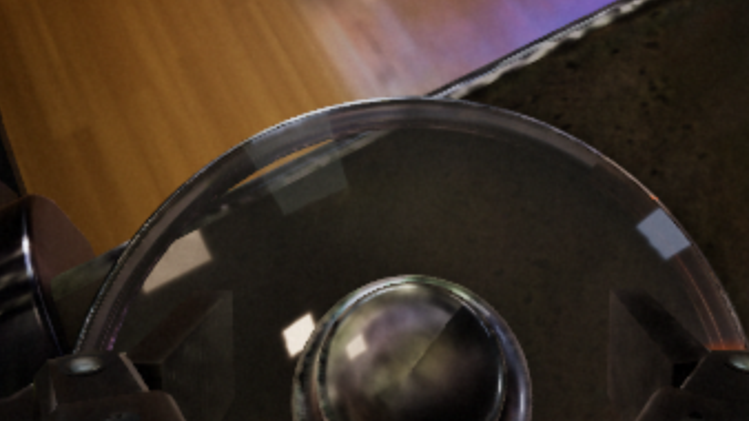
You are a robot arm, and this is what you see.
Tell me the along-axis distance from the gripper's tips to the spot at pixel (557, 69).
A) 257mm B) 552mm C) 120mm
C
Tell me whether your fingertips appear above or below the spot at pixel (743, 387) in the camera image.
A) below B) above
B
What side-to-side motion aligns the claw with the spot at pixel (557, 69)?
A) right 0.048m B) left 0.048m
A
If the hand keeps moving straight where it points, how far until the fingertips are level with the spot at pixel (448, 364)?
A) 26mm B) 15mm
B
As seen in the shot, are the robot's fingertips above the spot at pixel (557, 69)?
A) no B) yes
A
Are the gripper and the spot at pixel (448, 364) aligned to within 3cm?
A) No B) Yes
B
